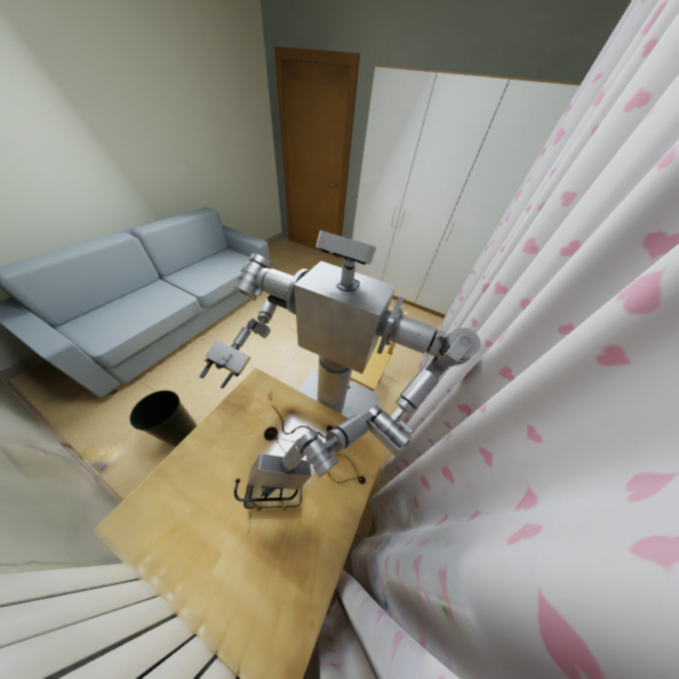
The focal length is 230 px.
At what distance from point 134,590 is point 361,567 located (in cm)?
85.0

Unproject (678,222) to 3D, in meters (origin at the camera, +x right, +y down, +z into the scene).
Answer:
(0.473, -0.164, 0.314)

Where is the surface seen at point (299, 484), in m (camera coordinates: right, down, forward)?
(-0.117, 0.423, 0.654)

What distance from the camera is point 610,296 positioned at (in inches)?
15.41

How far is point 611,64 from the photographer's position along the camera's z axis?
2.660 ft

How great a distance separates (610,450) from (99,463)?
7.921 ft

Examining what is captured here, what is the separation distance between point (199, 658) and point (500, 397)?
0.971 m

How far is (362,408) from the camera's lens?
1.495 m

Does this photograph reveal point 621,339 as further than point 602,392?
No

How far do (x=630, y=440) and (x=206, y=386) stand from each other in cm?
228.0

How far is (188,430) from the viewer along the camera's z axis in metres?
1.588

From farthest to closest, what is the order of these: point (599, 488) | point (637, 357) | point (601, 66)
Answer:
point (601, 66) → point (599, 488) → point (637, 357)

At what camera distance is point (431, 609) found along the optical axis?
0.414m

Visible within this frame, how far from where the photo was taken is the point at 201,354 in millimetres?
2174

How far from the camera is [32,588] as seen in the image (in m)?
0.442

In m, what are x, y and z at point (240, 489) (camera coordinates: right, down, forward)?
(-0.382, 0.581, 0.873)

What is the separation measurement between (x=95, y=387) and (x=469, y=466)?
94.03 inches

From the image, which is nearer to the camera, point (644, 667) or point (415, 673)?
point (644, 667)

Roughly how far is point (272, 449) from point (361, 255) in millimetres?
877

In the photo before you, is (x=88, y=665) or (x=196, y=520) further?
(x=196, y=520)

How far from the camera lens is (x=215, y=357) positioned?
0.925m

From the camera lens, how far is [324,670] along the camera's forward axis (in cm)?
61.0

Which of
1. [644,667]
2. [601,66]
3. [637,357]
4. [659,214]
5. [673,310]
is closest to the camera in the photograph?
[644,667]
